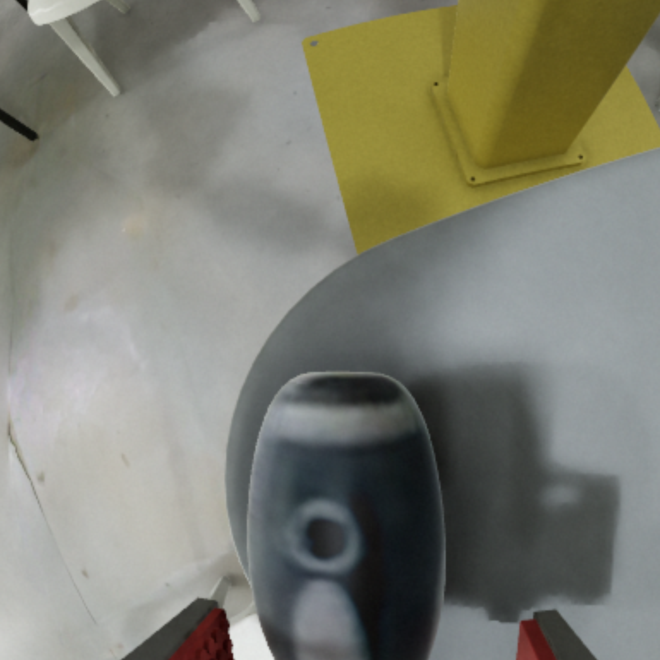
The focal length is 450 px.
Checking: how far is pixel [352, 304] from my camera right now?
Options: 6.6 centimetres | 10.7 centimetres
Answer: 10.7 centimetres
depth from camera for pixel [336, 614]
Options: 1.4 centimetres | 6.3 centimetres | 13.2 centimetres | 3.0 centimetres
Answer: 6.3 centimetres
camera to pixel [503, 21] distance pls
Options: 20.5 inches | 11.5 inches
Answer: 11.5 inches
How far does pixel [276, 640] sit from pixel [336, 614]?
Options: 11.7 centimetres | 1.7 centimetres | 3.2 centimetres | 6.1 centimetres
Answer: 1.7 centimetres
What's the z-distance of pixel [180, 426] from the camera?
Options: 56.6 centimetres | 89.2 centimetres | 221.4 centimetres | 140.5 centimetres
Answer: 89.2 centimetres
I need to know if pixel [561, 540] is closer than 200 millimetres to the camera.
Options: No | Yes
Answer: Yes
